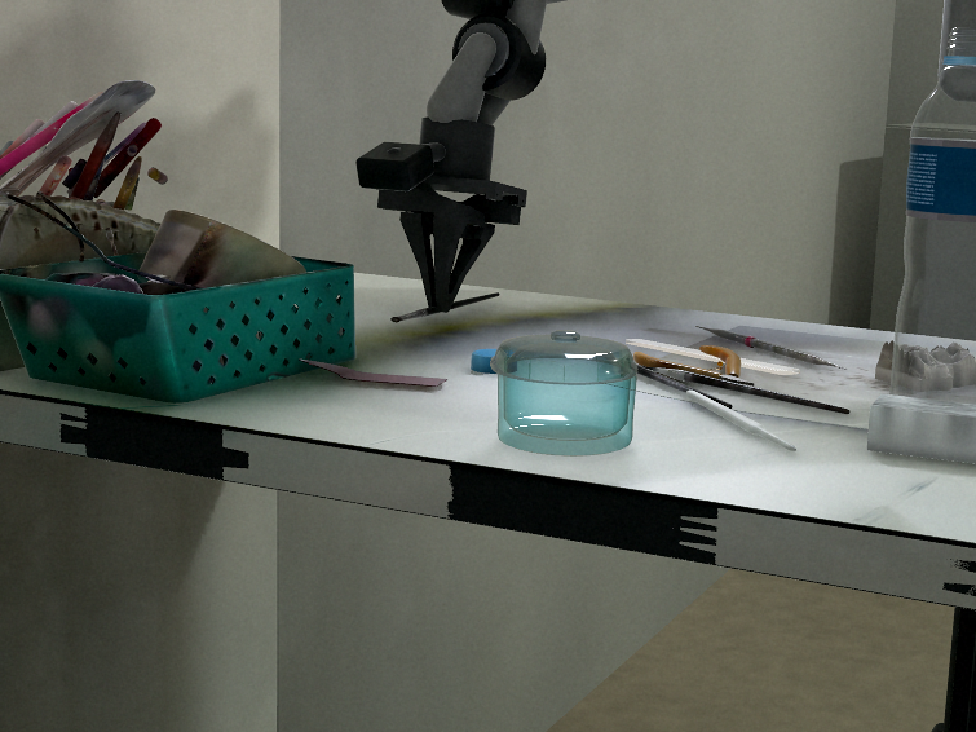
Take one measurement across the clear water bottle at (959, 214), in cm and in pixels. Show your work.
Physical span ≈ 20.5 cm
Edge pixels: (944, 400), (975, 28)
Span in the image = √((975 - 944)² + (400 - 28)²) = 373 px
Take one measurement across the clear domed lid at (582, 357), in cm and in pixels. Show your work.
Physical span ≈ 7.3 cm
Edge pixels: (492, 357), (633, 357)
Span in the image = 633 - 492 = 141 px
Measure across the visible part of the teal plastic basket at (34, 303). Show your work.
Physical span ≈ 20.8 cm
Edge pixels: (11, 331), (355, 328)
Span in the image = √((355 - 11)² + (331 - 328)²) = 344 px
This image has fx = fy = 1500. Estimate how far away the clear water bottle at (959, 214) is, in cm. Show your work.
Distance = focal length × physical span / span in the image = 1500 × 20.5 / 373 = 82.4 cm
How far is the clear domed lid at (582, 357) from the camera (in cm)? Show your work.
Distance = focal length × physical span / span in the image = 1500 × 7.3 / 141 = 77.7 cm
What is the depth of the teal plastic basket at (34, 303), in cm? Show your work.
Distance = focal length × physical span / span in the image = 1500 × 20.8 / 344 = 90.7 cm
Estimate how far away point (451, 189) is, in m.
1.174
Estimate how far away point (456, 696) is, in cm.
188.5
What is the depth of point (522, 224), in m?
1.901
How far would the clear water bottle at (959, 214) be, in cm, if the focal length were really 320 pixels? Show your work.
Distance = focal length × physical span / span in the image = 320 × 20.5 / 373 = 17.6 cm
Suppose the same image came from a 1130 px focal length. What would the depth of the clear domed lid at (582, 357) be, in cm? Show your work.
Distance = focal length × physical span / span in the image = 1130 × 7.3 / 141 = 58.5 cm
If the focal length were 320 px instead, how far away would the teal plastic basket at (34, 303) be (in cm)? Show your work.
Distance = focal length × physical span / span in the image = 320 × 20.8 / 344 = 19.3 cm
